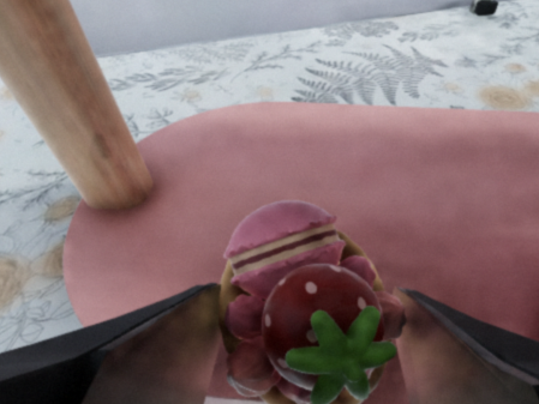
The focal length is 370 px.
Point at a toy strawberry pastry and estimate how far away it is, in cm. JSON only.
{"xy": [328, 321], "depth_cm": 6.8}
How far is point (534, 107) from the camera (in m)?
0.293
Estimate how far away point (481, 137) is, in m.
0.217
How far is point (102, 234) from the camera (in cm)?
16.7
